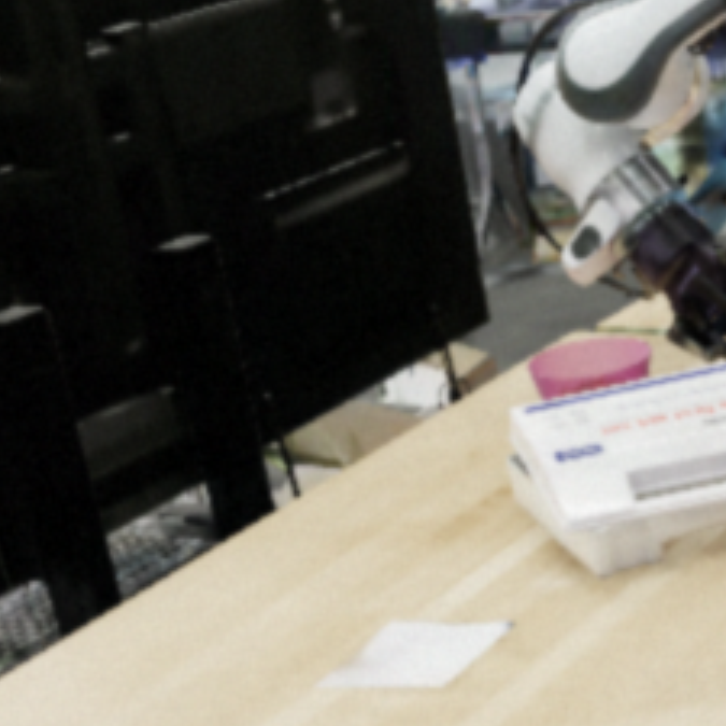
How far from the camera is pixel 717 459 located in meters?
1.395

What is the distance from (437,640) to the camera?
1310 mm

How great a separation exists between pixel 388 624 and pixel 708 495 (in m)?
0.259

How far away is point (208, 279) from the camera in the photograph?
6.905ft

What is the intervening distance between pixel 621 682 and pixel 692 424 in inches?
11.76

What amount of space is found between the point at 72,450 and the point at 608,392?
2.210 ft

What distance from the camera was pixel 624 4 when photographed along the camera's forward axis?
158.7 cm

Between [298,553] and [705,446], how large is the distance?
35.5 centimetres

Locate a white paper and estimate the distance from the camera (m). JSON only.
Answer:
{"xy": [414, 643], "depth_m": 1.312}

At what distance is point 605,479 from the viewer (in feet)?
4.541

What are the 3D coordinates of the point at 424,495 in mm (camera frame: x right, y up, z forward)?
(54, -116, 1601)

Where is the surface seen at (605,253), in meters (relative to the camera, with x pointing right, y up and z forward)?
(0.223, 0.101, 1.685)

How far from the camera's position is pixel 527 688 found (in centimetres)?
121.8

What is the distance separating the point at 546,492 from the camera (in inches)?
55.57

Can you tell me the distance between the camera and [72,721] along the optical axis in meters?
1.302
